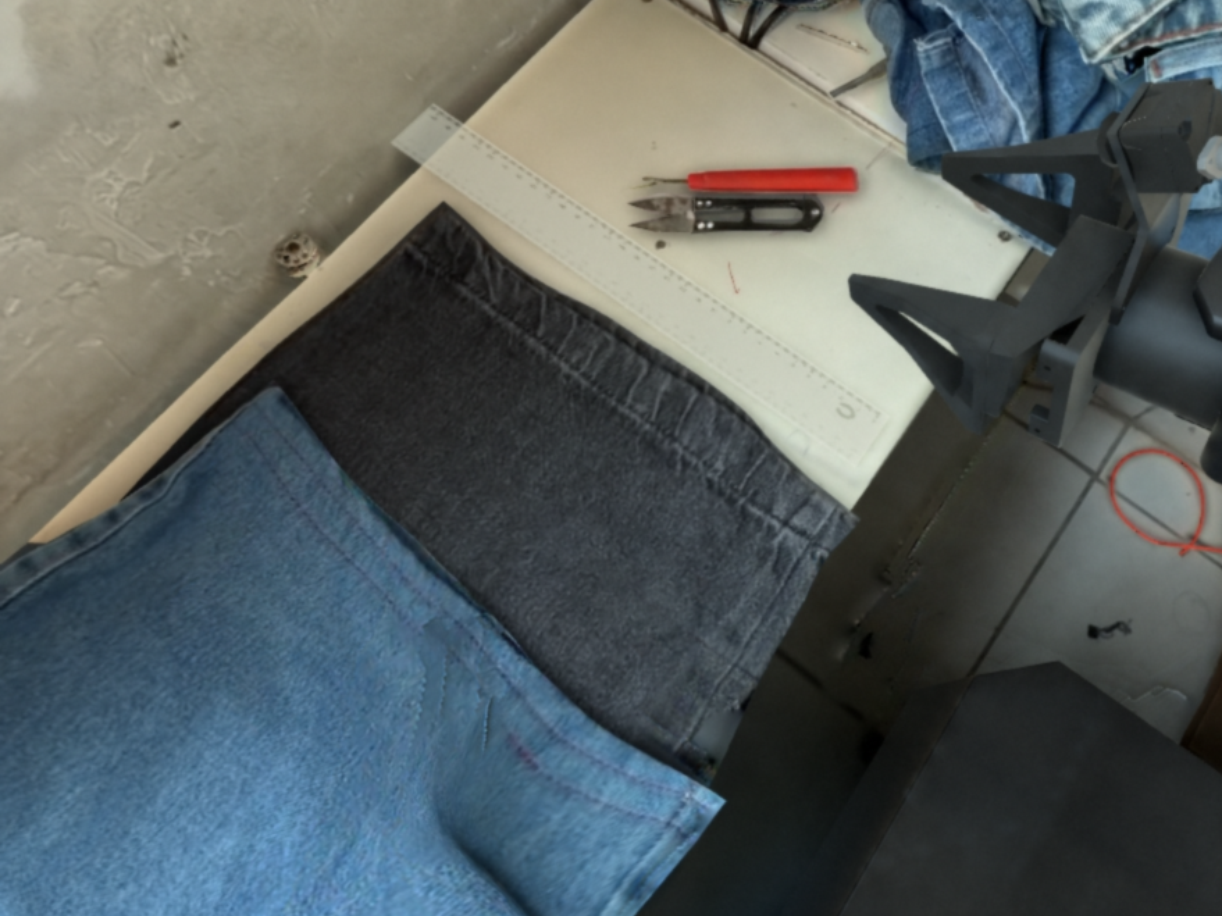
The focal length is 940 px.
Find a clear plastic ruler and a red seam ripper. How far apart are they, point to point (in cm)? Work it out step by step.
Clear plastic ruler: pixel (818, 419), depth ≈ 47.3 cm
Red seam ripper: pixel (850, 177), depth ≈ 51.8 cm
Difference in the image plane ≈ 13.4 cm
Depth difference = 51.8 - 47.3 = 4.5 cm
Distance = sqrt(difference in the image plane^2 + depth difference^2) = sqrt(13.4^2 + 4.5^2) = 14.1 cm
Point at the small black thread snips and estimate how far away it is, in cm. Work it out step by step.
Location: (718, 205)
Opposite edges: (657, 213), (822, 213)
Size in the image = 822 - 657 = 165 px
Real size ≈ 9.0 cm
Distance = focal length * real size / size in the image = 940 * 9.0 / 165 = 51.3 cm
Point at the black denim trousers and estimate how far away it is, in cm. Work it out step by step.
Location: (626, 584)
Opposite edges: (274, 348), (783, 636)
Size in the image = sqrt((783 - 274)^2 + (636 - 348)^2) = 585 px
Real size ≈ 28.2 cm
Distance = focal length * real size / size in the image = 940 * 28.2 / 585 = 45.3 cm
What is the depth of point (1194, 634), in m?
1.21
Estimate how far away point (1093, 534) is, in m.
1.24
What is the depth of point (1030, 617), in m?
1.19
